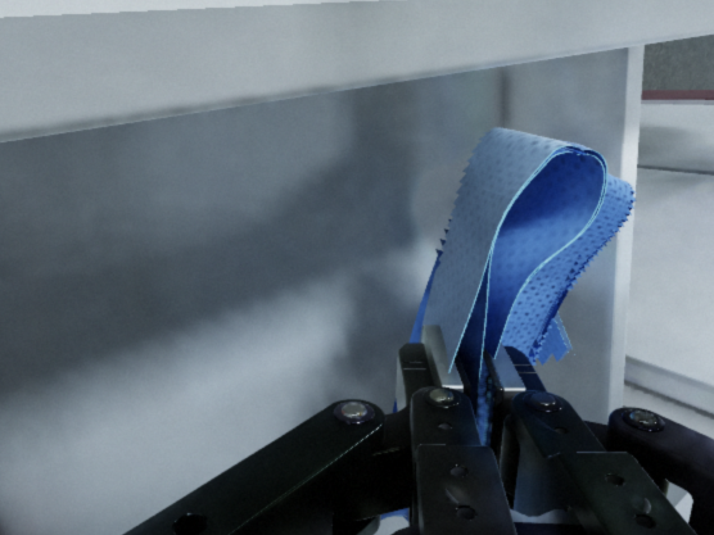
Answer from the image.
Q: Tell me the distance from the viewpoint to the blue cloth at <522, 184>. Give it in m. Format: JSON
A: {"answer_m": 0.127}
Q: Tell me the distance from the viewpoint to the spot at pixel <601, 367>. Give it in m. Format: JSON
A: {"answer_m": 0.308}
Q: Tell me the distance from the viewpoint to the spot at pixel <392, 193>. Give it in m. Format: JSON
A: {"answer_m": 0.271}
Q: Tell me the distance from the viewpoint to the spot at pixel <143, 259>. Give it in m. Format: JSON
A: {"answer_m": 0.206}
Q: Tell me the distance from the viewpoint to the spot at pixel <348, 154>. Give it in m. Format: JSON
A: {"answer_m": 0.250}
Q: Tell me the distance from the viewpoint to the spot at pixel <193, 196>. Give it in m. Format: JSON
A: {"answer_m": 0.212}
